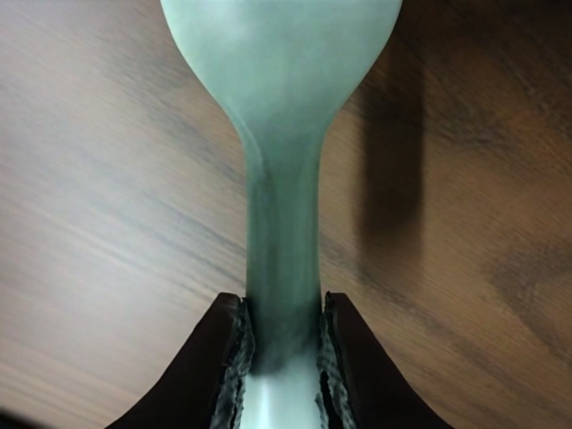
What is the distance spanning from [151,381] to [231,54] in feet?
0.560

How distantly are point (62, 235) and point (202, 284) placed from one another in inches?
1.97

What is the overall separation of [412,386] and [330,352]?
142 millimetres

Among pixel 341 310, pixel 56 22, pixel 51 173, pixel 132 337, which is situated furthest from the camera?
pixel 132 337

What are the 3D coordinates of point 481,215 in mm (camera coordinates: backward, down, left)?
(-173, 0, -65)

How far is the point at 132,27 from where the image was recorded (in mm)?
143

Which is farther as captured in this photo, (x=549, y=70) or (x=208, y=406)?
(x=549, y=70)

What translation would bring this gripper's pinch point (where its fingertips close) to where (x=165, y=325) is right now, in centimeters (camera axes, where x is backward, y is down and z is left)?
(-9.3, 2.2, 4.5)

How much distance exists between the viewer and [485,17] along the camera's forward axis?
0.469 feet

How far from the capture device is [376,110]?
0.510 ft

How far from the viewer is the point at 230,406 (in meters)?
0.067

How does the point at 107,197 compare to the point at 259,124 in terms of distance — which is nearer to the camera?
the point at 259,124

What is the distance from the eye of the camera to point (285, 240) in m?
0.088

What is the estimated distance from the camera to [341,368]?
0.071m

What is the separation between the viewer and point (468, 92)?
153 millimetres

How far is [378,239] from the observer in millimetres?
177

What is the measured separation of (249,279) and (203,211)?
3.19 inches

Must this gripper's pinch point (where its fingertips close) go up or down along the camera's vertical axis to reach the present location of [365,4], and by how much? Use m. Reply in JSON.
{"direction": "up", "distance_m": 0.047}

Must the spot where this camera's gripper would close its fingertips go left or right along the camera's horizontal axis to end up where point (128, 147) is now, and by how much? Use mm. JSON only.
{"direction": "left", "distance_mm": 48}

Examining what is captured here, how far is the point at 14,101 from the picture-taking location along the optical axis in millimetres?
153

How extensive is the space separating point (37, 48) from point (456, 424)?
212 millimetres

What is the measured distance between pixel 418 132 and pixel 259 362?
0.302 ft

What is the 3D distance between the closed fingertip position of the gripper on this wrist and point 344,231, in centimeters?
7.8

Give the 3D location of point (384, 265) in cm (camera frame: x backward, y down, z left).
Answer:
(-18.2, 1.8, -3.4)

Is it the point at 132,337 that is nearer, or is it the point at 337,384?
the point at 337,384

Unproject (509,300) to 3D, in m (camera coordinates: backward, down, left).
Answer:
(-0.190, 0.031, -0.082)

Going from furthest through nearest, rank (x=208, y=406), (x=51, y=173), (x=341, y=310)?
1. (x=51, y=173)
2. (x=341, y=310)
3. (x=208, y=406)
